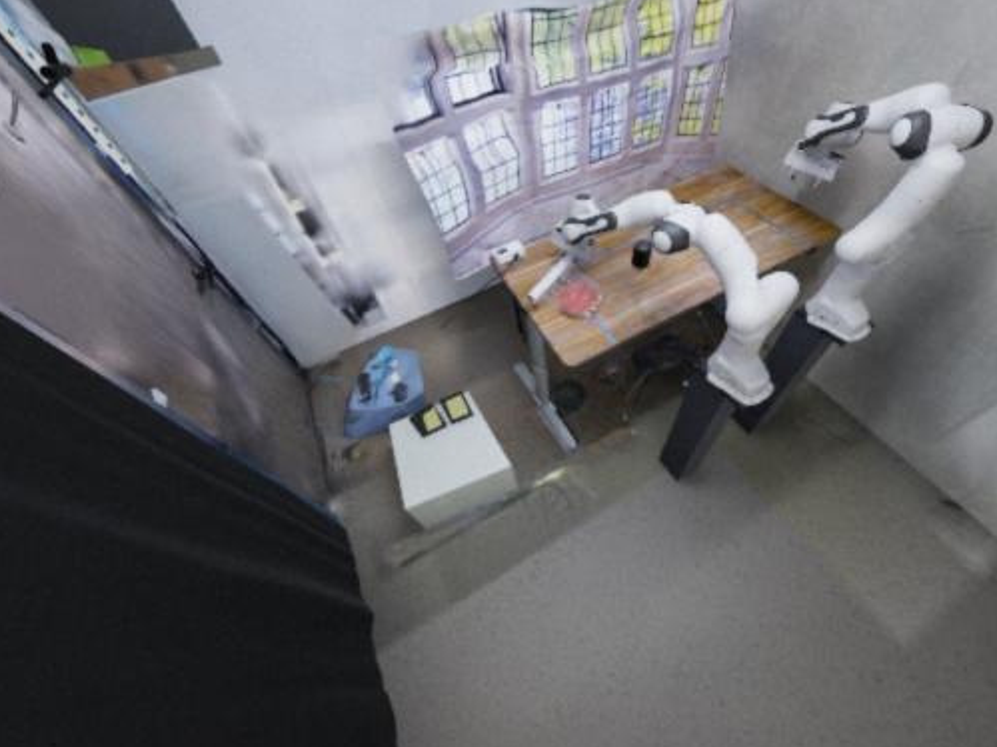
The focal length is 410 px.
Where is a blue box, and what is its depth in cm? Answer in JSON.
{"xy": [374, 422], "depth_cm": 221.8}
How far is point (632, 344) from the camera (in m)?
2.637
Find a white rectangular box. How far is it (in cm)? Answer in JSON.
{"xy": [442, 436], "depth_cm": 198.2}
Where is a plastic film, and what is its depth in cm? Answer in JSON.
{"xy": [590, 298], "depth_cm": 163.7}
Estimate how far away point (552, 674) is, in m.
1.641
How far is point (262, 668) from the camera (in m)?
1.044
